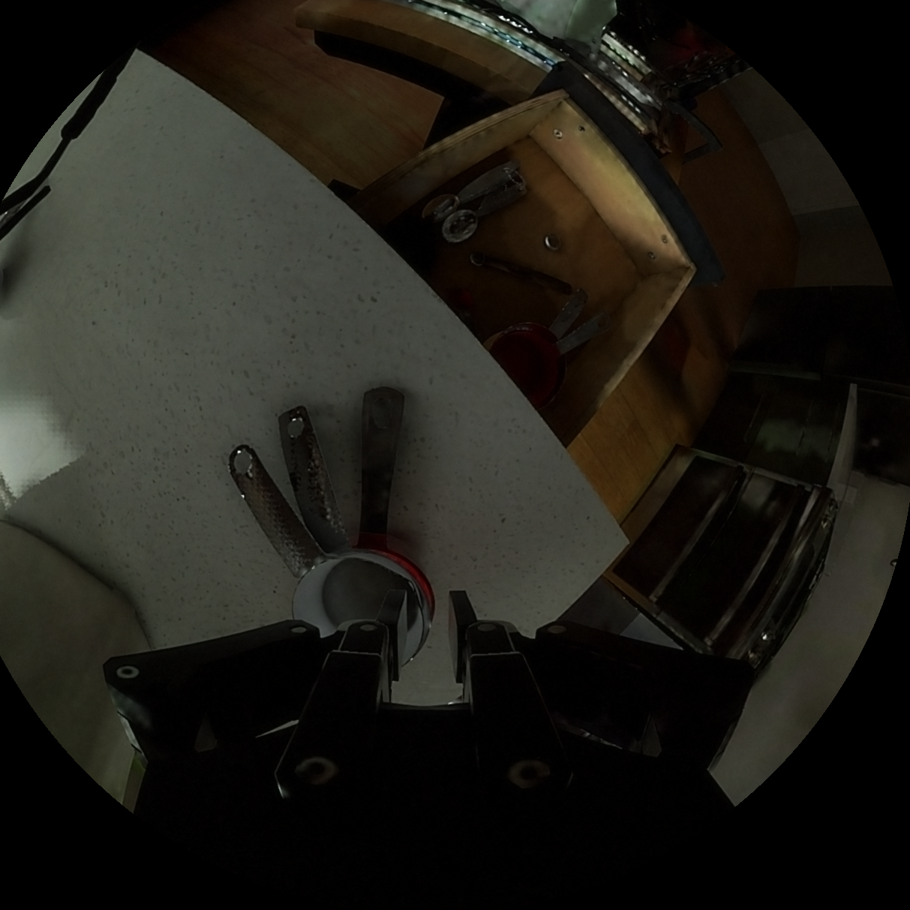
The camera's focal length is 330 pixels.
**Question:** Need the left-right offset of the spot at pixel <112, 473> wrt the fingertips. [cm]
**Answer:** left 19.0 centimetres

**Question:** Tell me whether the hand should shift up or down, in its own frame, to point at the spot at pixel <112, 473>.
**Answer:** up

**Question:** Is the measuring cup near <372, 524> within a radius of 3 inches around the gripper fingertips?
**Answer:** yes

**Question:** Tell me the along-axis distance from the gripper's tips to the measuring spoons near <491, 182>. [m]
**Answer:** approximately 0.114 metres

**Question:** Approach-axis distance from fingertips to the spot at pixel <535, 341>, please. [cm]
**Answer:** approximately 16.8 centimetres

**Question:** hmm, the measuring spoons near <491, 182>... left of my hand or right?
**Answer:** right

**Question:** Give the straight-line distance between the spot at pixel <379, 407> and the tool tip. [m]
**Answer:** approximately 0.099 metres

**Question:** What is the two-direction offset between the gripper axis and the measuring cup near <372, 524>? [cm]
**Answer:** left 2.5 centimetres / up 3.4 centimetres

